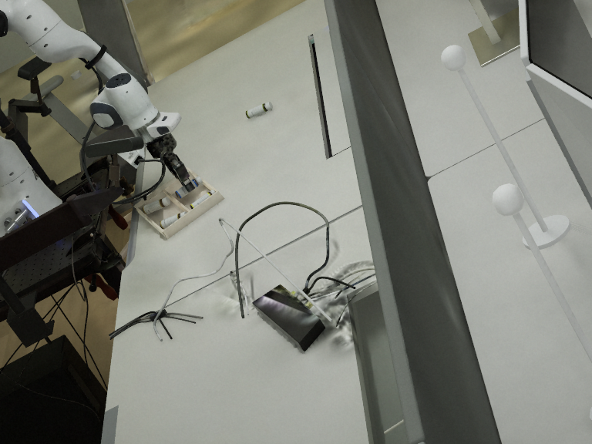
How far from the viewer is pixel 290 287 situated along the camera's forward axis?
347.8 centimetres

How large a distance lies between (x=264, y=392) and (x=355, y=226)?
55.8 centimetres

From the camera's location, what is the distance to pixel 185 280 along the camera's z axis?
3.796 m

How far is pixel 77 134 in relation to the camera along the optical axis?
6.031 m

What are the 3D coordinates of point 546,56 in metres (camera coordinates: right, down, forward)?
(0.388, -0.255, 2.450)

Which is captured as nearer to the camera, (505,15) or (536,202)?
(536,202)

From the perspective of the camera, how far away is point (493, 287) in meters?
3.036

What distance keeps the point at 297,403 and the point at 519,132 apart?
87.3 centimetres

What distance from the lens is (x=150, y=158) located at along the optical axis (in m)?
4.625

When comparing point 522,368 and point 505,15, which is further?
point 505,15

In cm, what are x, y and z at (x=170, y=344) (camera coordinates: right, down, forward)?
(-28.1, 27.4, 355.3)

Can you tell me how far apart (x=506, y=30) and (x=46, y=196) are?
1.320 m

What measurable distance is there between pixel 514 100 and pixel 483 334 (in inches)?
36.12

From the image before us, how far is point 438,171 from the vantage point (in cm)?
357.6

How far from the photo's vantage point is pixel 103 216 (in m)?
4.326

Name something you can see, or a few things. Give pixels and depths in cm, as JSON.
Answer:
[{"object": "black box", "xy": [306, 326], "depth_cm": 323.7}]

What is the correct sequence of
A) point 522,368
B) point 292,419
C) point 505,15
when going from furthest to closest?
point 505,15
point 292,419
point 522,368

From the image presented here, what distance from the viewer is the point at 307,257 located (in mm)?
3560
